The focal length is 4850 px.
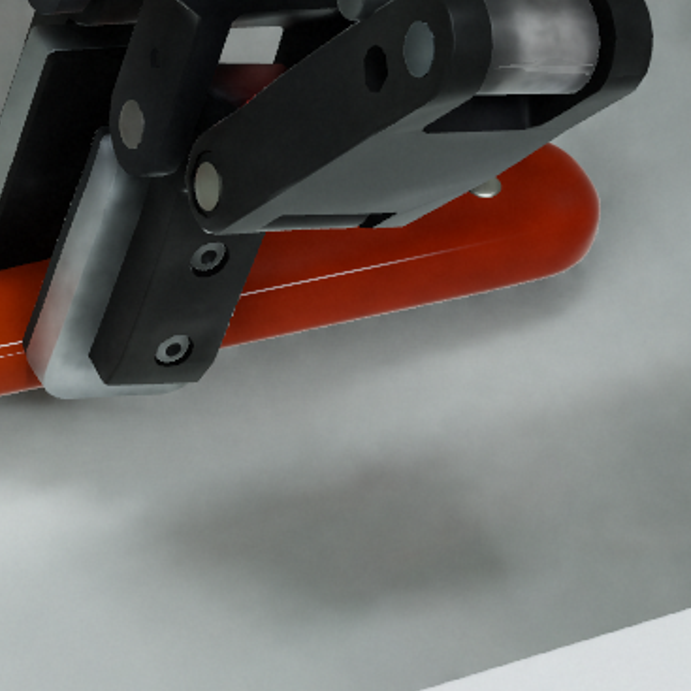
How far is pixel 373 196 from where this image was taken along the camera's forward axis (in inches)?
20.51

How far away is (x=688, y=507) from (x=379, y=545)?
38 mm

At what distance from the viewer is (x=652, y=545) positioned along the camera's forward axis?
0.59 meters

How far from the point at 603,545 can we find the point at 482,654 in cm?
2.3

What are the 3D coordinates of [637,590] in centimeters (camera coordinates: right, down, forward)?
(3.5, 2.9, 58.2)

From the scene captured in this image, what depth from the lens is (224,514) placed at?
589 mm

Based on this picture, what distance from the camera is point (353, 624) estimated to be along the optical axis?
578 millimetres

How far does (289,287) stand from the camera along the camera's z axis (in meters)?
0.59

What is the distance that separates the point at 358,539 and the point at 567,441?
30 mm

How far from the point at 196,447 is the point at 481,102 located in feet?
0.34

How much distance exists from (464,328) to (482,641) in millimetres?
50

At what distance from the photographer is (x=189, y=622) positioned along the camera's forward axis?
1.895 ft

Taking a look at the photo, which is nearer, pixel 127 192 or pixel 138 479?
pixel 127 192

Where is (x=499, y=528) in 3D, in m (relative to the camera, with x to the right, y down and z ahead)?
(0.019, 0.022, 0.588)

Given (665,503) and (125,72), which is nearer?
(125,72)

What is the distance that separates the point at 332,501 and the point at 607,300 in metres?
0.05

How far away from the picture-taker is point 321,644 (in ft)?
1.89

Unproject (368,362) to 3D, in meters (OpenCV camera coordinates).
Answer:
(0.003, 0.002, 0.606)

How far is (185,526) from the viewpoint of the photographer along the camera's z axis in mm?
588

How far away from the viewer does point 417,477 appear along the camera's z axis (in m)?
0.59
